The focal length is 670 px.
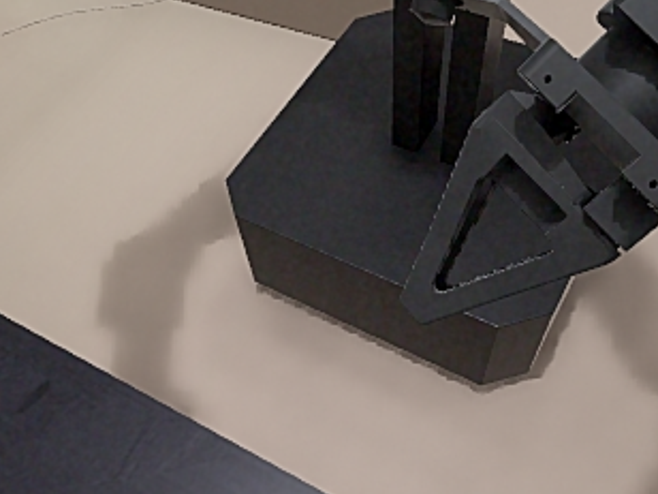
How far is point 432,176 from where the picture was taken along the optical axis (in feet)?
3.923

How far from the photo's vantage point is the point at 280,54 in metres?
1.795

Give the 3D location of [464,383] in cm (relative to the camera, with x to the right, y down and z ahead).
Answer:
(24.7, 25.4, 121.9)

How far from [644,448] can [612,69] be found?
1.072 m

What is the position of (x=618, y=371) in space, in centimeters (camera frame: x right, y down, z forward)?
(51.8, 22.8, 121.4)

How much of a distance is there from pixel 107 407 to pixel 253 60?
1.490m

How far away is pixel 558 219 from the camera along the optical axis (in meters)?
0.238

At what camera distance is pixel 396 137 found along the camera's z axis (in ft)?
4.033

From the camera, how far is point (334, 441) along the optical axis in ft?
3.838

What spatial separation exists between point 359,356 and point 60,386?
88.3 cm

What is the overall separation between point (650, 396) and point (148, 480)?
41.31 inches

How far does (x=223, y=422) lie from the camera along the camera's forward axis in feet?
3.956

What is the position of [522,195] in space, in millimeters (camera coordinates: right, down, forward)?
(68, -17, 246)

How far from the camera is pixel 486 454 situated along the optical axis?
1.139 metres

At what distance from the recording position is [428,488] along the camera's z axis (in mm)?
1110

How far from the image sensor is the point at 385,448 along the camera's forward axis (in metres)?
1.157

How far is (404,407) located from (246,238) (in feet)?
1.371
